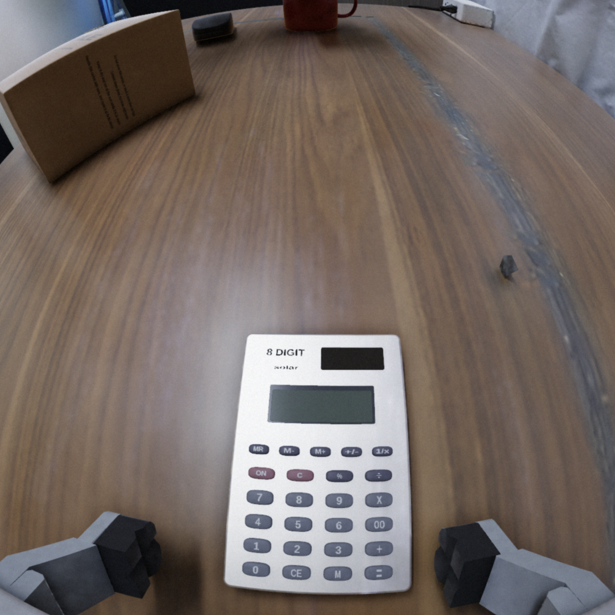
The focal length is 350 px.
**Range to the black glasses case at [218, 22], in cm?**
37.4 cm

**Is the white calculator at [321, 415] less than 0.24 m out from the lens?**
yes

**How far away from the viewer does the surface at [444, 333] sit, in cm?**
12.9 cm

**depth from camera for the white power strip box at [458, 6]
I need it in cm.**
48.8 cm

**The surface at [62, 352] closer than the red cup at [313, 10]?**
yes

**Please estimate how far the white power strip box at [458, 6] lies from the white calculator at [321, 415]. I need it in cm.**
82.2 cm

